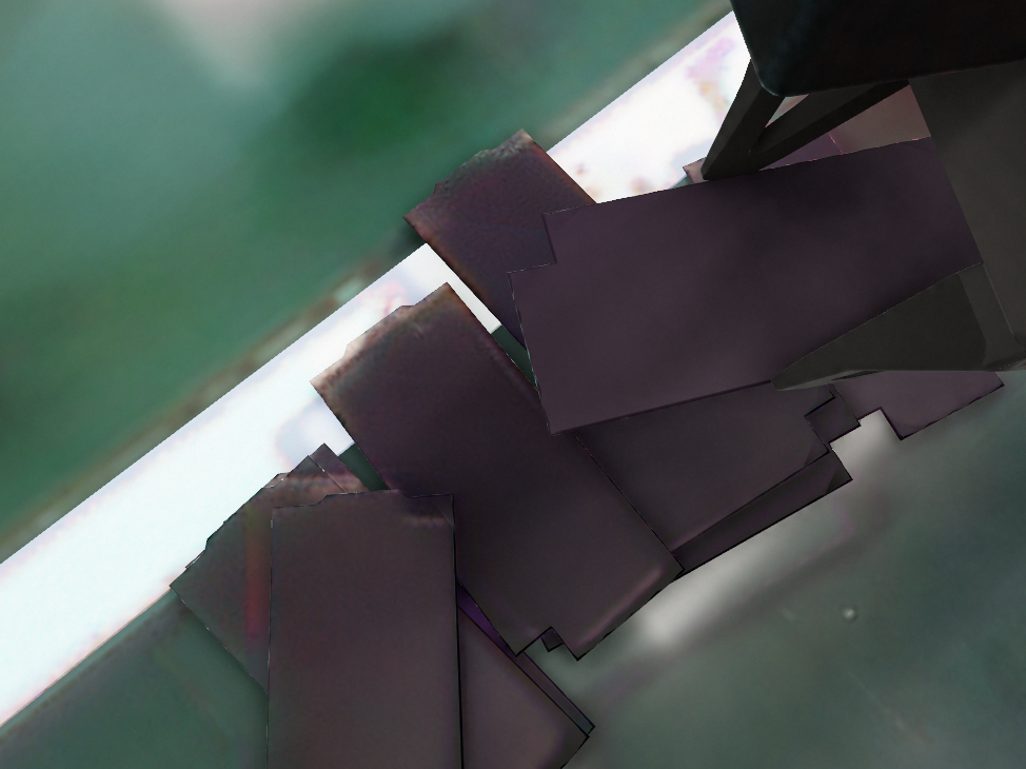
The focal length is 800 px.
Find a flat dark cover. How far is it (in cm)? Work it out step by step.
Location: (453, 398)
Endpoints: (366, 330), (614, 630)
Size in pixels = sqrt((614 - 366)^2 + (630 - 330)^2) = 389 px
Real size ≈ 14.2 cm
Depth = focal length * real size / size in pixels = 800 * 14.2 / 389 = 29.2 cm
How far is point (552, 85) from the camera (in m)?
0.35
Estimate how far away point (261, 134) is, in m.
0.34
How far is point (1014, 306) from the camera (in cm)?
14.5
